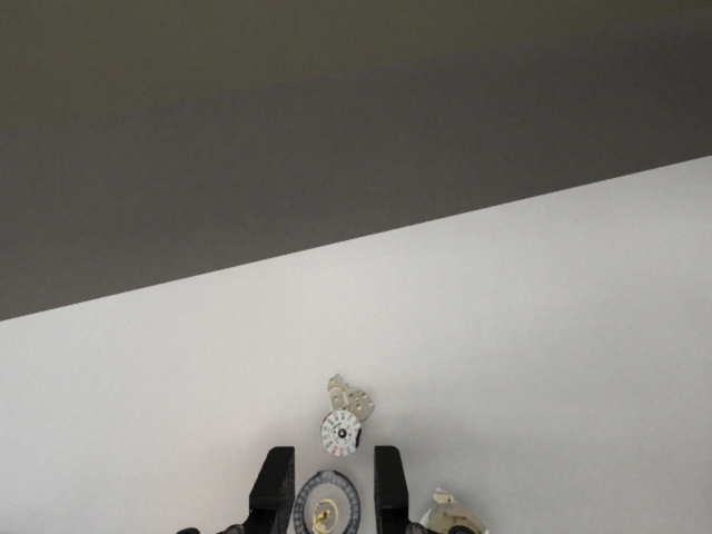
Q: Tell me the distance from the camera to the train bridge. Measure in inches. Round it.
A: 4 inches
Q: Depth to the dark grey date ring, please. Measure in inches. Round it.
A: 4 inches
